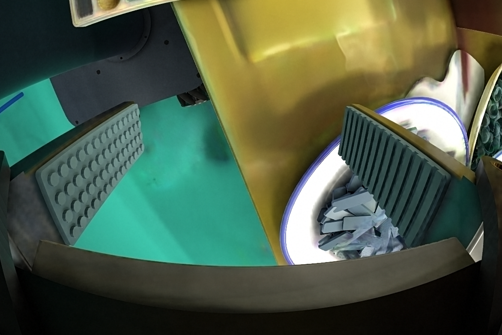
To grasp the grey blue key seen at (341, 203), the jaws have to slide right.
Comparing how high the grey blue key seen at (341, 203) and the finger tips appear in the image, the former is lower.
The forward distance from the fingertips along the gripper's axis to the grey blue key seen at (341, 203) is 31 millimeters.
